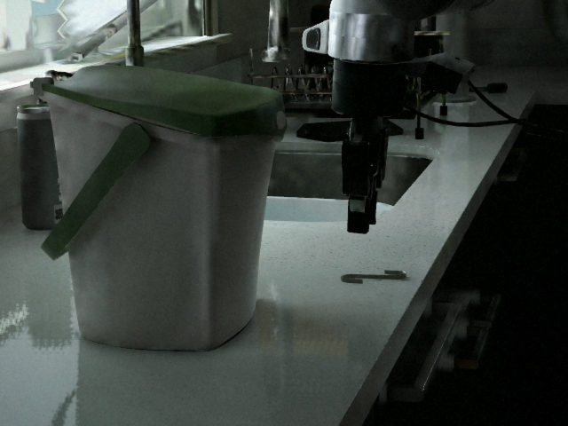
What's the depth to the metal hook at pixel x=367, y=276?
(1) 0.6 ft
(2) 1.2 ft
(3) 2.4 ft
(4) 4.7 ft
4
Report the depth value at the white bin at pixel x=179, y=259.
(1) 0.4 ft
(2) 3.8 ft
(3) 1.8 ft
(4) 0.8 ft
2
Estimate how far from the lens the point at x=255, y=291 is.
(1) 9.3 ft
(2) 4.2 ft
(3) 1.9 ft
2
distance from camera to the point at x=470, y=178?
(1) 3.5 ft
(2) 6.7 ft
2
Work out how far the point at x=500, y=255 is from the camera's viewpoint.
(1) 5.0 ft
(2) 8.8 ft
2
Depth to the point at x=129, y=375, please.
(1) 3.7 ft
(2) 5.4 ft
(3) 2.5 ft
1
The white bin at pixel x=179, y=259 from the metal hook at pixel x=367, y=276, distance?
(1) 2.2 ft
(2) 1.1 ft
2
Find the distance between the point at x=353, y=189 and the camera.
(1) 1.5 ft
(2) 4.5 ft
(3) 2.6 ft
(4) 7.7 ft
2
